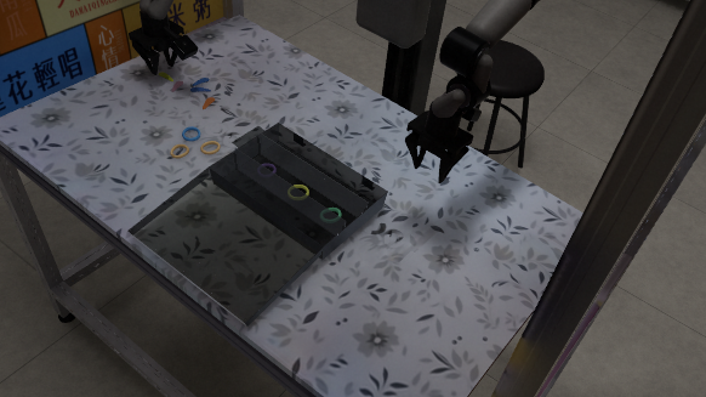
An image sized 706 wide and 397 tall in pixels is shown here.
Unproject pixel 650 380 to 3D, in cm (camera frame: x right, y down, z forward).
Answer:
(92.5, 56.5, 192.1)

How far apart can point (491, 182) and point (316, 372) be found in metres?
0.594

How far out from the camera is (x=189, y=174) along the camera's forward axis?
4.352 feet

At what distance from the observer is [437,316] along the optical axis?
1131 millimetres

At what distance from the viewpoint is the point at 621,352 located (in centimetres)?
198.5

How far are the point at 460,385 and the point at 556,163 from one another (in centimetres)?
176.2

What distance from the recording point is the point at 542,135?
2728 mm

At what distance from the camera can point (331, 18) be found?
322.9 cm

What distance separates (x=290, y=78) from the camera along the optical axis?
5.205 ft

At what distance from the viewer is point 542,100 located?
290.9 centimetres

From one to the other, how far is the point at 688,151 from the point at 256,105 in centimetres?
91.7

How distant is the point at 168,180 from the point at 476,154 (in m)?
0.664

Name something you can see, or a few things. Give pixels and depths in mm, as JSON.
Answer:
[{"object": "grey transparent storage box", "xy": [251, 237], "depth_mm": 1198}]

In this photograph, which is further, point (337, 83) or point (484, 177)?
point (337, 83)

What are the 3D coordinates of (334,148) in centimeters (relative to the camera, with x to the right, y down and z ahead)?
(-4.0, -10.9, 141.7)

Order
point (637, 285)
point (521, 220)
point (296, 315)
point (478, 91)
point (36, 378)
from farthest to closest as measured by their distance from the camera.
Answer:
1. point (637, 285)
2. point (36, 378)
3. point (521, 220)
4. point (296, 315)
5. point (478, 91)

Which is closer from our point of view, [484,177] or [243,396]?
[484,177]

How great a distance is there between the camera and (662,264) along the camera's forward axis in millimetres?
2264
